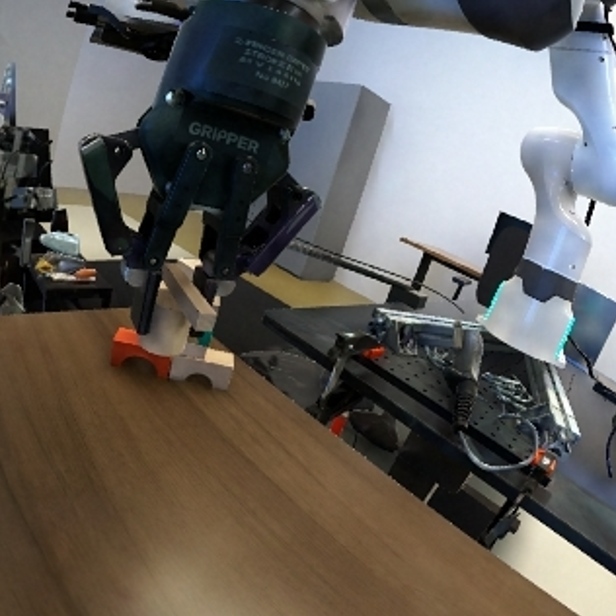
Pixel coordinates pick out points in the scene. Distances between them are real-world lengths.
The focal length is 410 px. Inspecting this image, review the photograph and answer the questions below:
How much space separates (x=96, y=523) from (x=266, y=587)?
11.3 cm

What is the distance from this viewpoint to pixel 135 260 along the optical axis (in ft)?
0.63

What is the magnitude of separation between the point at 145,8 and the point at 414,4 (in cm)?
15.4

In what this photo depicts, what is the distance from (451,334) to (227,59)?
60.3cm

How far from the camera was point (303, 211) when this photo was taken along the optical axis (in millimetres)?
227

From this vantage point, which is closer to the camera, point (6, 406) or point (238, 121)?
point (238, 121)

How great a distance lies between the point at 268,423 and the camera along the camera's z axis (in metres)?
0.38

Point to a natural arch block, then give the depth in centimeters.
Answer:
(215, 363), 39.2 centimeters

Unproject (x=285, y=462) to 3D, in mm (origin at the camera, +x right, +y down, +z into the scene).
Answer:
(-17, 132, 332)

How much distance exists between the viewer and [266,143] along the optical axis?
19.9 centimetres

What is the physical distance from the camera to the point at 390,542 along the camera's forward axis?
10.93 inches

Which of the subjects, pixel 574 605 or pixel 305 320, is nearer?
pixel 305 320

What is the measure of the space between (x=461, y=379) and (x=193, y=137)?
1.384 feet

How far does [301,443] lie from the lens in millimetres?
366

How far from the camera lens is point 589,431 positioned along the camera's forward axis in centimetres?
57.0

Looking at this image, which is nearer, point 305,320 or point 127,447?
point 127,447

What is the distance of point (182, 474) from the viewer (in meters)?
0.28

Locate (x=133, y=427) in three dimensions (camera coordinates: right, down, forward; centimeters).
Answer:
(-14.1, 9.8, 30.4)
